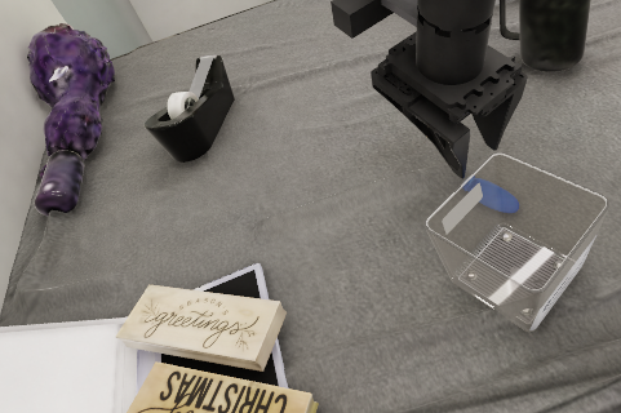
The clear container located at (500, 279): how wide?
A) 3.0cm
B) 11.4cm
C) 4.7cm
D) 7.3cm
B)
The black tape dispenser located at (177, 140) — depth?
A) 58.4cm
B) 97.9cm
A)
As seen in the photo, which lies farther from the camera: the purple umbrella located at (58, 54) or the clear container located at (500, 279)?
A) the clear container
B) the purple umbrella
B)
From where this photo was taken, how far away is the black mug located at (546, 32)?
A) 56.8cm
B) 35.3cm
A)
